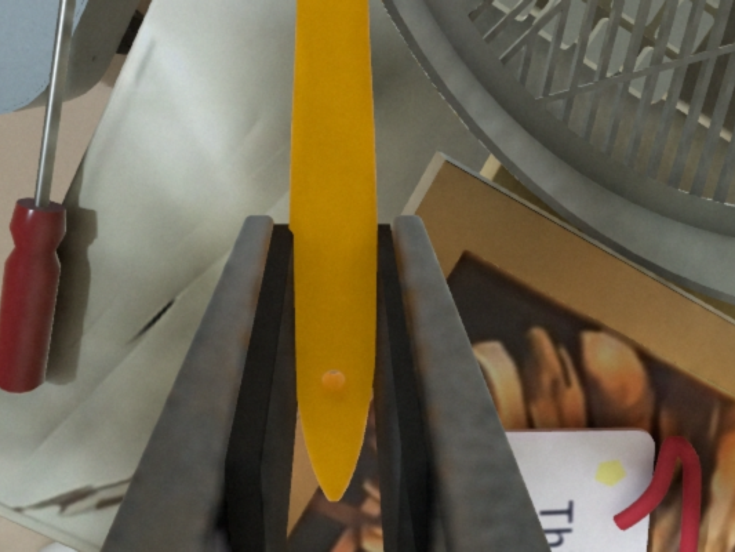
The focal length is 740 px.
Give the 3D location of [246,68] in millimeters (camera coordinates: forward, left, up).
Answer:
(280, 46, 79)

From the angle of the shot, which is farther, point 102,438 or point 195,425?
point 102,438

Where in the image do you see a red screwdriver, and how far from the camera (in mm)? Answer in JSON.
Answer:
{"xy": [26, 311], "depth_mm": 284}

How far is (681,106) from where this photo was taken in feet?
0.909

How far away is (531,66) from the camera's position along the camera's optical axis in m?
0.283

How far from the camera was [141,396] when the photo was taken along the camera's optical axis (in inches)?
12.60

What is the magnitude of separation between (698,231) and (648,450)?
81 millimetres

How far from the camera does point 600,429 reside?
22.7 centimetres

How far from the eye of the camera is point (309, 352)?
10.7cm

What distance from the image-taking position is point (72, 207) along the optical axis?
0.964 ft

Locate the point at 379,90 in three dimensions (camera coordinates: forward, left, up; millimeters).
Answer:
(284, -5, 71)

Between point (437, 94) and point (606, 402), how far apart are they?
131mm

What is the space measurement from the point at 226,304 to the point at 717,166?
0.269 m

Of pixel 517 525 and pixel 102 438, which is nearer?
pixel 517 525

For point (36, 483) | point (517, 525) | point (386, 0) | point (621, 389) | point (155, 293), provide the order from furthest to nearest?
1. point (36, 483)
2. point (155, 293)
3. point (621, 389)
4. point (386, 0)
5. point (517, 525)

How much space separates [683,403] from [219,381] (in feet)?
0.655

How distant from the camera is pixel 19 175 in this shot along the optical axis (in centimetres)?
96.6

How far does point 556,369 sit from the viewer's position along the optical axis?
22.7cm
